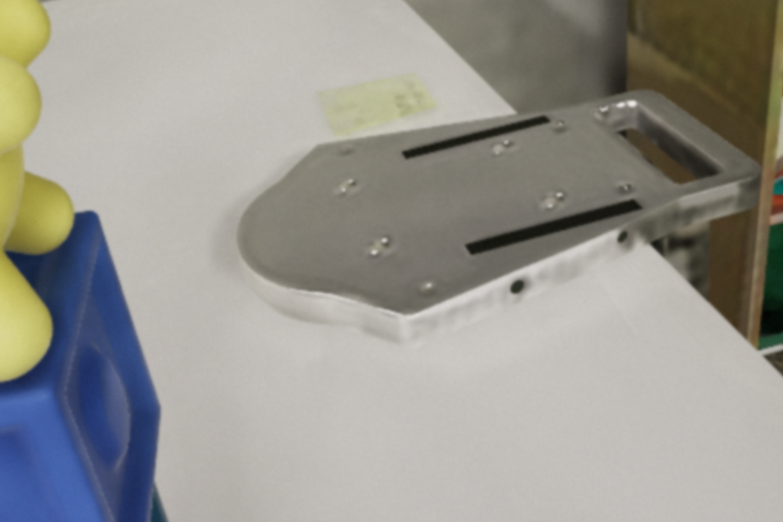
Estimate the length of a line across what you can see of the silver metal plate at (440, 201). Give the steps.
True size ≈ 27.9 cm
Edges: (241, 264), (760, 181)
Apparent size = √((760 - 241)² + (264 - 181)²) = 526 px
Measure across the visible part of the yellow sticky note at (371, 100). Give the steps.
True size ≈ 7.7 cm
Edges: (325, 114), (423, 85)
Apparent size = √((423 - 325)² + (114 - 85)²) = 102 px
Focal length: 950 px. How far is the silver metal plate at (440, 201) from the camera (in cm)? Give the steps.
Distance from the camera = focal length · true size / apparent size = 950 · 27.9 / 526 = 50.4 cm
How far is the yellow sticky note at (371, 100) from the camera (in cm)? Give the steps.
Distance from the camera = focal length · true size / apparent size = 950 · 7.7 / 102 = 71.7 cm
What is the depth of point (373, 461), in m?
0.401
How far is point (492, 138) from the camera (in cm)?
58.4
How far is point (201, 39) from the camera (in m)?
0.872
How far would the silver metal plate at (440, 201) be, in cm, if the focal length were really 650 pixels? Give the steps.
Distance from the camera = focal length · true size / apparent size = 650 · 27.9 / 526 = 34.5 cm
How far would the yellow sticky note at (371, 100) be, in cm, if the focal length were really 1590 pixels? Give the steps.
Distance from the camera = focal length · true size / apparent size = 1590 · 7.7 / 102 = 120.0 cm
